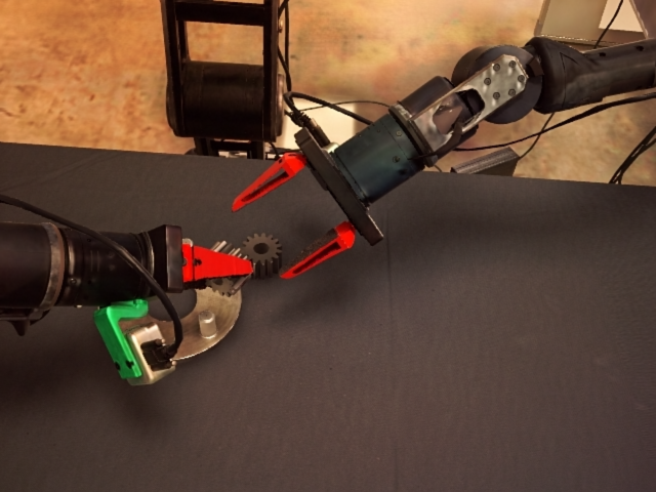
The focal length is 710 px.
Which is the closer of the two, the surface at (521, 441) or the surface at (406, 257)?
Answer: surface at (521, 441)
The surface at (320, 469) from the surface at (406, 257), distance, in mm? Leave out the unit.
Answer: 254
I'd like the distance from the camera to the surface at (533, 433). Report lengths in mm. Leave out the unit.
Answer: 634
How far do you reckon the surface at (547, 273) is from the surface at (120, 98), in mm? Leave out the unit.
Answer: 1872
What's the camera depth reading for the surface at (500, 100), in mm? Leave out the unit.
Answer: 565
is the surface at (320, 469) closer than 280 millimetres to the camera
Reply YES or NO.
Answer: NO
